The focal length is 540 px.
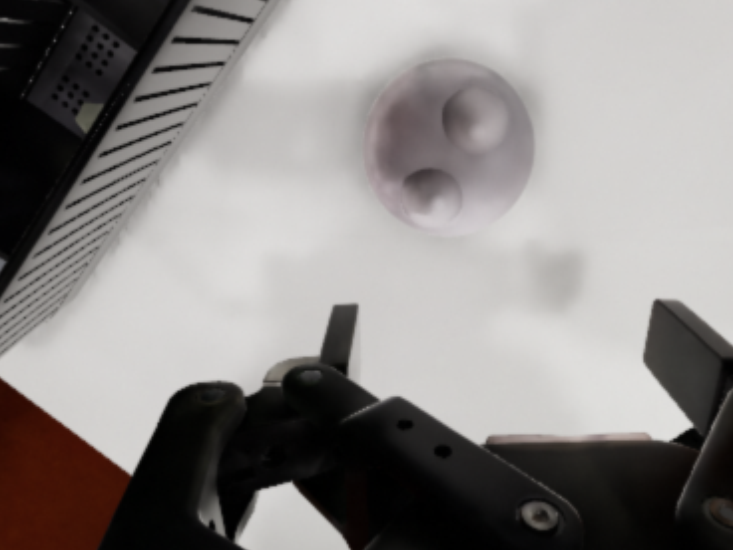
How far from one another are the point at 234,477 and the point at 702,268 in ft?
0.852

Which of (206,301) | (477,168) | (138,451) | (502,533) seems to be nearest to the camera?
(502,533)

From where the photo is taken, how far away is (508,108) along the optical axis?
0.218 m

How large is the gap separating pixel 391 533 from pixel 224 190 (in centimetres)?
21.6

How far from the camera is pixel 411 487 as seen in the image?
0.081 metres

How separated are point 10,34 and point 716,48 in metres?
0.281

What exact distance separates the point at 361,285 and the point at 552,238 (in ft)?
0.330

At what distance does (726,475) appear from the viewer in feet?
0.239

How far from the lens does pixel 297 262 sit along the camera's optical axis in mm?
278

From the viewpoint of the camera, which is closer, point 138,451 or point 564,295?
point 564,295

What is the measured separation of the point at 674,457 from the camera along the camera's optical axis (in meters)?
0.087

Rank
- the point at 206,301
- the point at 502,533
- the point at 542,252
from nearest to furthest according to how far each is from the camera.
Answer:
the point at 502,533 < the point at 542,252 < the point at 206,301

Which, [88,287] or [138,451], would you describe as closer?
[88,287]

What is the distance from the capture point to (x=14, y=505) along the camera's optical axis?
1.966 ft

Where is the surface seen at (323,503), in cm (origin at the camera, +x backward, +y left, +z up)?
(-10.9, 0.8, -4.6)

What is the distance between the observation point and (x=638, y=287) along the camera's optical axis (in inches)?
10.73

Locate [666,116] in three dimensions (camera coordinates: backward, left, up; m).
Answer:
(-0.242, -0.142, 0.074)

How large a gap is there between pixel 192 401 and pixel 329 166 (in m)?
0.173

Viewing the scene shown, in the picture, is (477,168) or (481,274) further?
(481,274)

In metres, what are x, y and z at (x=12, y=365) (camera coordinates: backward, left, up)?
(-0.309, 0.185, -0.049)

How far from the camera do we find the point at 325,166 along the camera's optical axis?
0.260 meters

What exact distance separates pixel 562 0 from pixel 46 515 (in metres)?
0.713

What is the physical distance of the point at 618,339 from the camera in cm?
28.4
